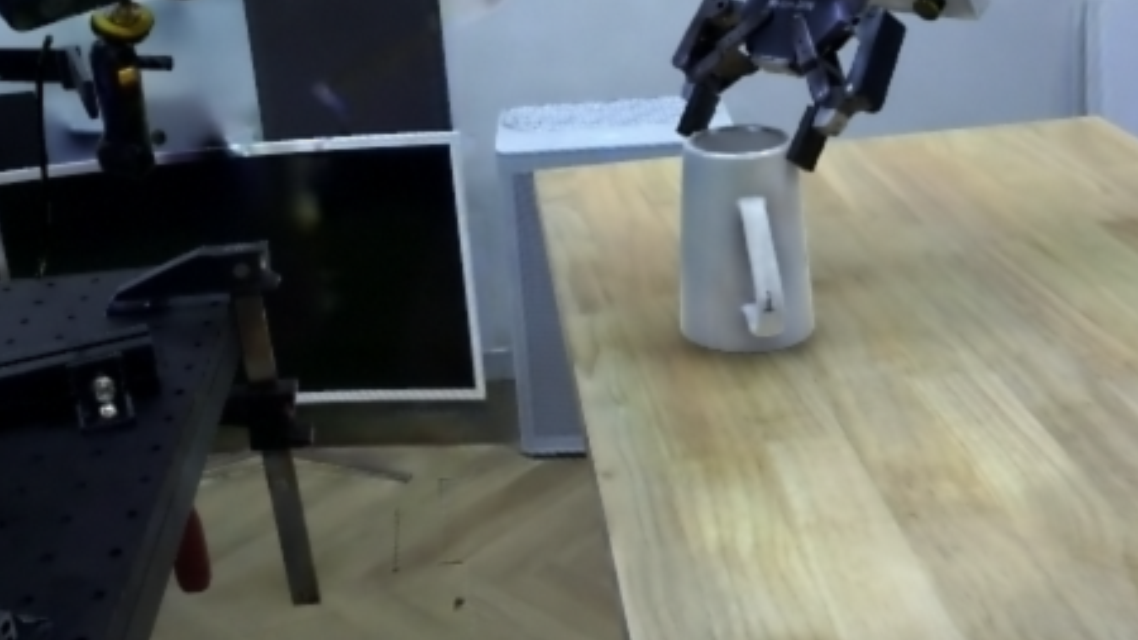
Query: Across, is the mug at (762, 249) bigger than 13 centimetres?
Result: No
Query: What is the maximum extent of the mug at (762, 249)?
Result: Approximately 14.7 centimetres
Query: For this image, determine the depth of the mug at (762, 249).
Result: Approximately 79.5 centimetres
